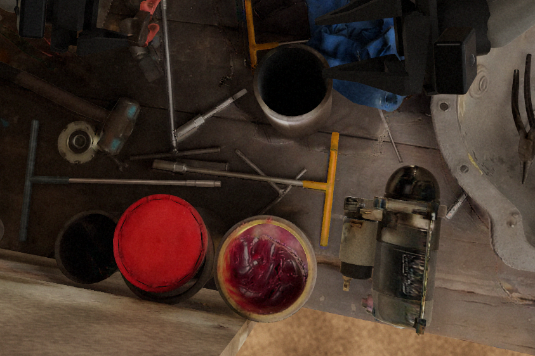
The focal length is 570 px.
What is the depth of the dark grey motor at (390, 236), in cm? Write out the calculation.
Actual span ≈ 18.7 cm
Endpoints: (379, 321), (401, 166)
Apparent span = sqrt((401 - 379)^2 + (321 - 166)^2) = 157 px
Distance from the camera = focal length * actual span / apparent span = 570 * 18.7 / 157 = 67.9 cm
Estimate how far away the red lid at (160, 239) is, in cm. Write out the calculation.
Actual span ≈ 10.5 cm
Endpoints: (160, 193), (160, 292)
Apparent span = 292 - 193 = 99 px
Distance from the camera = focal length * actual span / apparent span = 570 * 10.5 / 99 = 60.5 cm
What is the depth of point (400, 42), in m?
0.538
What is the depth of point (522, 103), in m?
0.745
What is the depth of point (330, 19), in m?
0.507
